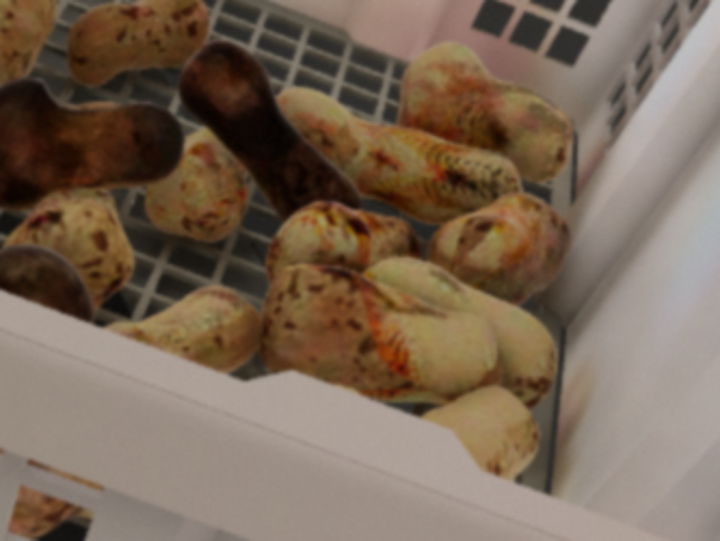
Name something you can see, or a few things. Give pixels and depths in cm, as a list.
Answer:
- dark brown food (236, 94): 52.7 cm
- brown elongated food (85, 152): 49.4 cm

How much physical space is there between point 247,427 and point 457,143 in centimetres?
37.7

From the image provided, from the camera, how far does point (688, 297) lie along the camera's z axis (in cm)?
47.3

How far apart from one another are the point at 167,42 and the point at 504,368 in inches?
7.26

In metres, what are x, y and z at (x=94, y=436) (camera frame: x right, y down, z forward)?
(-0.038, 0.024, 0.244)

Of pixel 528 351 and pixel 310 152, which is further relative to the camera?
pixel 310 152

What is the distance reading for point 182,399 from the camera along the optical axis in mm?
240

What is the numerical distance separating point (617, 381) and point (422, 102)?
149 millimetres

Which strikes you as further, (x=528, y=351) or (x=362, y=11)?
(x=362, y=11)

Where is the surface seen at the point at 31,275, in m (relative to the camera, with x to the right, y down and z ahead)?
(-0.084, 0.001, 0.438)

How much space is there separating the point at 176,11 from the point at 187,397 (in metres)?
0.375

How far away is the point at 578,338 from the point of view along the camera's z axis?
1.820 ft

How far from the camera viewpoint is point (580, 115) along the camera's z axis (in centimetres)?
68.6

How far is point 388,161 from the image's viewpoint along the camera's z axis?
0.569m

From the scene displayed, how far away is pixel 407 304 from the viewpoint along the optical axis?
1.594ft

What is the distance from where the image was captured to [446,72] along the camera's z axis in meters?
0.603

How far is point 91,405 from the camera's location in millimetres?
240
